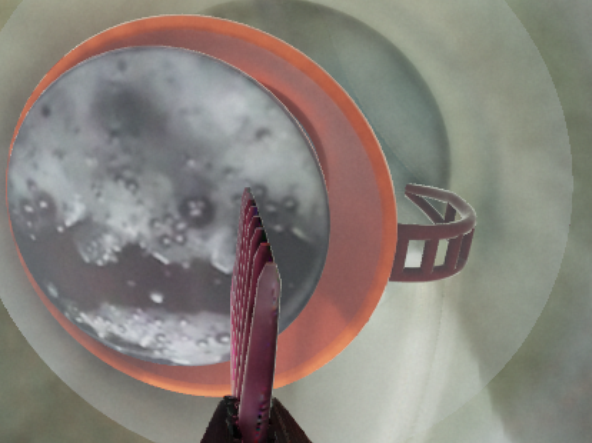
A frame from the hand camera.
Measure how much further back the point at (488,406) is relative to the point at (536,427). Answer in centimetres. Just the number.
2.4
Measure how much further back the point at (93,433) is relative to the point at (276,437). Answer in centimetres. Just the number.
6.7
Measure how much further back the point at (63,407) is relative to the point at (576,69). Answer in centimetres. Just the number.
5.1
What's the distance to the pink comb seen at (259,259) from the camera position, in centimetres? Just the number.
6.4
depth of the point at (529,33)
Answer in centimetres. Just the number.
8.1
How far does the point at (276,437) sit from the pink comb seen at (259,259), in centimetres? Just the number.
3.2
